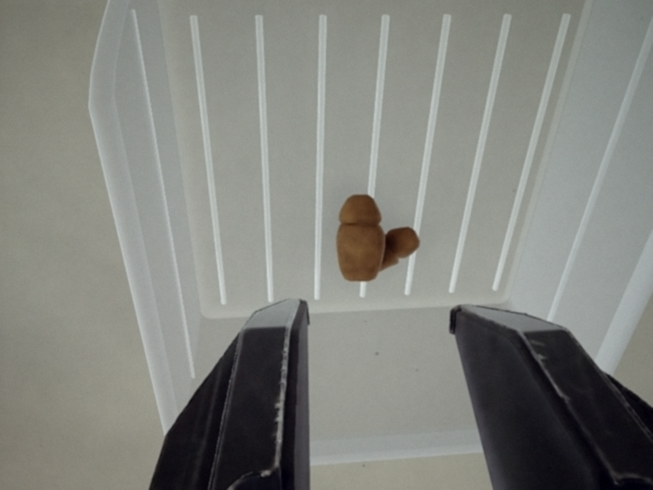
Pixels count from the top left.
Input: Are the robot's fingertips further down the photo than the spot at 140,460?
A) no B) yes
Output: A
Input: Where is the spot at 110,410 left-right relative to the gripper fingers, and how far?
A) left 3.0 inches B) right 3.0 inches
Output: A
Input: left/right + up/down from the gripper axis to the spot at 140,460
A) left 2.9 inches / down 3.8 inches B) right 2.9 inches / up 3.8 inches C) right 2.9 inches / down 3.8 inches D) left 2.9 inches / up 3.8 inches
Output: A
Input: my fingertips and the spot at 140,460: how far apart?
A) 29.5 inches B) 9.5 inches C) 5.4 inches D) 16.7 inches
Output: C
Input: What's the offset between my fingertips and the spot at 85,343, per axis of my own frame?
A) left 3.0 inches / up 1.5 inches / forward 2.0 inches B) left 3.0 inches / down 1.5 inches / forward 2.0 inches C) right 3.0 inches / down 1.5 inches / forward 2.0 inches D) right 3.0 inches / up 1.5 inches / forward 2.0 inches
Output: B
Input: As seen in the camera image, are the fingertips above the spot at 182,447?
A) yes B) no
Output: A
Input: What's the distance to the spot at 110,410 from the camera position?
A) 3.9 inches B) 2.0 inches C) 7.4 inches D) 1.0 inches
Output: C
